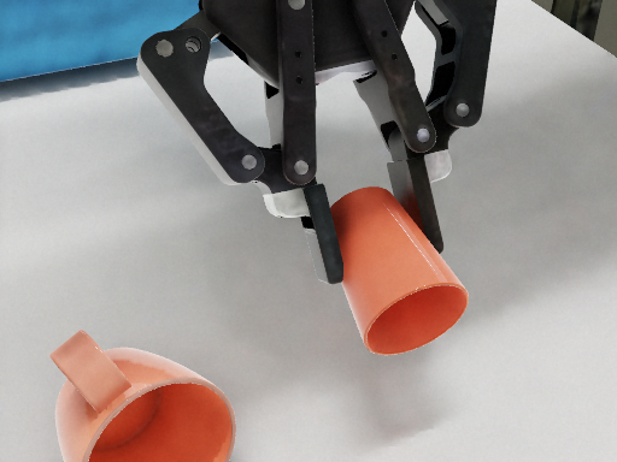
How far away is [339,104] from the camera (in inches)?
18.51

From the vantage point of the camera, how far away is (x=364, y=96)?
1.002 feet

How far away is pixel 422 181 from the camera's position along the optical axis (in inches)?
11.42

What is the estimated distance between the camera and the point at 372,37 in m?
0.276

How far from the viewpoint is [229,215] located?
39.7cm

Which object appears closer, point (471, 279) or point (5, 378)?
point (5, 378)

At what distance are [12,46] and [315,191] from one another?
0.283m

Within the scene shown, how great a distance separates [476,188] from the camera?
0.410 m

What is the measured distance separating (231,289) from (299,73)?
0.125 meters

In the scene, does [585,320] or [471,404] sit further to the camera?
[585,320]

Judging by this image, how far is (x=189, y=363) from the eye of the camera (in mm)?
328

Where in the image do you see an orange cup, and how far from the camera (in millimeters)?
(407, 314), 298 millimeters

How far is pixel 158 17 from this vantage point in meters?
0.491

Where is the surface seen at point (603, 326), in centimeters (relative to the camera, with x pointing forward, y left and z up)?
(34.0, -12.8, -4.2)

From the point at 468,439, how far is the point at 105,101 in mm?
301

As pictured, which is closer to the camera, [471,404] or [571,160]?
[471,404]

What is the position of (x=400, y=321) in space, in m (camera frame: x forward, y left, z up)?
(0.297, -0.035, -0.035)

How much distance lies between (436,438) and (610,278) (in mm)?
123
